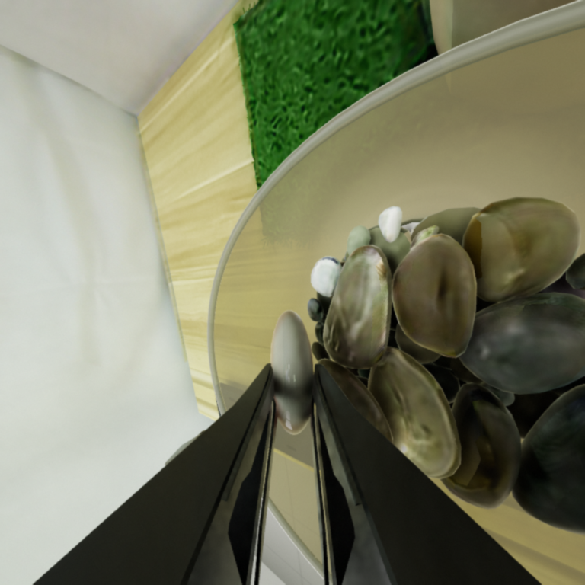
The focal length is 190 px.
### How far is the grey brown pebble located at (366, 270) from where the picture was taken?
9.8 centimetres

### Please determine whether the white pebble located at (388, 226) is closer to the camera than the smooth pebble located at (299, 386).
no

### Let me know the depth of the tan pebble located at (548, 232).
6.9 centimetres

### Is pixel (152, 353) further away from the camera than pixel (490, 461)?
yes

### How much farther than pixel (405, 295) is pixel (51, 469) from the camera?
17.4 centimetres

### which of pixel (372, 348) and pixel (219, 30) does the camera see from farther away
pixel (219, 30)

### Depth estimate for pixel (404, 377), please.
10.0 centimetres

